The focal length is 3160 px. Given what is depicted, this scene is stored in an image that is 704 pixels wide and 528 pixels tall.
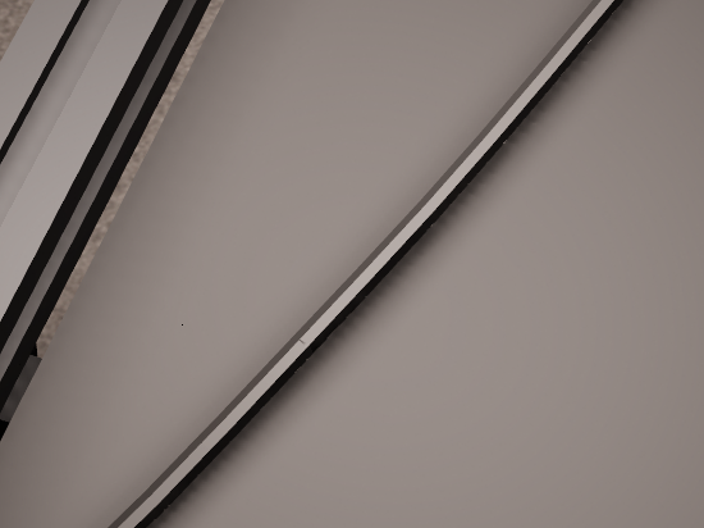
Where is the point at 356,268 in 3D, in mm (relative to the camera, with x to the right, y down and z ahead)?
(1, 1, 746)

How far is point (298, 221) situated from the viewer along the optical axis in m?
0.754

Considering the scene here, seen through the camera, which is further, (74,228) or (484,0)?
(484,0)

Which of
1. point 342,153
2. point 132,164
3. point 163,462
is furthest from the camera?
point 132,164

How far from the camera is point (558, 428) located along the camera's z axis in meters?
0.722

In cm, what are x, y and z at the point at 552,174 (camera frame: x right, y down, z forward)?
(4.9, -2.2, 76.5)

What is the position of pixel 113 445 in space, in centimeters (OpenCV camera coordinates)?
(-5.4, 4.1, 71.4)

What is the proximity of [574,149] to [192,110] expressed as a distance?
0.307ft

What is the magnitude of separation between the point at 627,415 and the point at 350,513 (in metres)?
0.069

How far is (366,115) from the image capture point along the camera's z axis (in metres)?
0.773

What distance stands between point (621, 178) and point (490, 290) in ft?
0.154

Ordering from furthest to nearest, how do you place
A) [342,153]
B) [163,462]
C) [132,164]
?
1. [132,164]
2. [342,153]
3. [163,462]

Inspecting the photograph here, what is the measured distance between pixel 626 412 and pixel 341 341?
0.068m

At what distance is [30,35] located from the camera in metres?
0.754

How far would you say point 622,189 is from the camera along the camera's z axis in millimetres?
763

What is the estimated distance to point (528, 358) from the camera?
0.733 meters

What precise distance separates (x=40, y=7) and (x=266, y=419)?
0.389ft

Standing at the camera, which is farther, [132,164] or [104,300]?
[132,164]

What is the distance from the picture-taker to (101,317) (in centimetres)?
73.5

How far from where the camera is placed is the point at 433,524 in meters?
0.705

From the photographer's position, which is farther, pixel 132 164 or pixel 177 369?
pixel 132 164

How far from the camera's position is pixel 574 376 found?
730mm

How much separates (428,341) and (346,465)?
0.039m
